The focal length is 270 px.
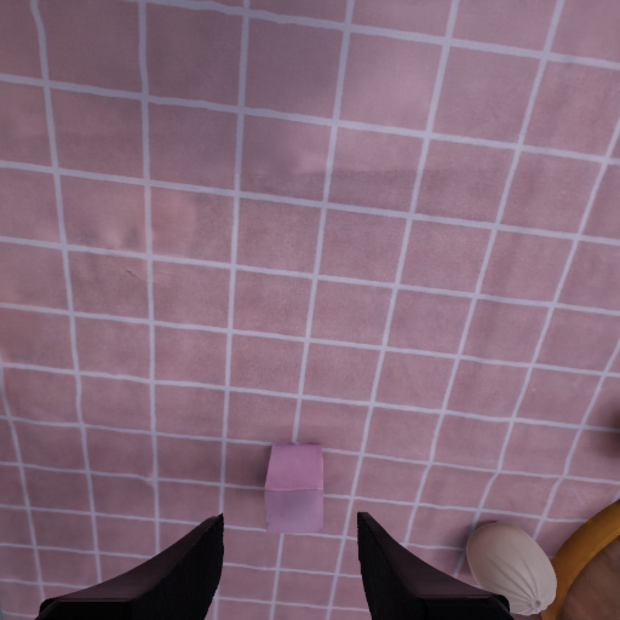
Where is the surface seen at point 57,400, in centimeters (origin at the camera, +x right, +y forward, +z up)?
(-16.4, 17.7, -5.9)

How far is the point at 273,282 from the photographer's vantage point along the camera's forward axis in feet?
0.520

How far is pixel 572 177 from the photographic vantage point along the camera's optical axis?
0.469ft

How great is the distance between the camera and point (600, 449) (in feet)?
0.614

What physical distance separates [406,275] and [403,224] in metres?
0.028

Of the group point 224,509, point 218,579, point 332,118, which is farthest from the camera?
point 224,509

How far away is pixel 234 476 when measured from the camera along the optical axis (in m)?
0.194

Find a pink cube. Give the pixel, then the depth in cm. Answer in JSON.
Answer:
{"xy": [293, 493], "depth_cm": 15.3}

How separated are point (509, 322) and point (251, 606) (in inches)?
11.84

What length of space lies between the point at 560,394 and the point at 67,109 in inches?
12.77

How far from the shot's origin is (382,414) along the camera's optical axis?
0.181 metres

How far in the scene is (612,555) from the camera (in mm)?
187

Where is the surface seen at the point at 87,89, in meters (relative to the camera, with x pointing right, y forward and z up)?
(-0.109, 0.134, 0.108)

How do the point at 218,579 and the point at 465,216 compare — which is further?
the point at 465,216

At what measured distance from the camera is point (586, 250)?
15.3cm

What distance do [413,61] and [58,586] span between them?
43.8cm

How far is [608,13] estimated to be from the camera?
12.5 centimetres

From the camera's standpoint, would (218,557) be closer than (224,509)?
Yes

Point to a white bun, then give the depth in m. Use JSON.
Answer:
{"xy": [506, 549], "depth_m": 0.182}
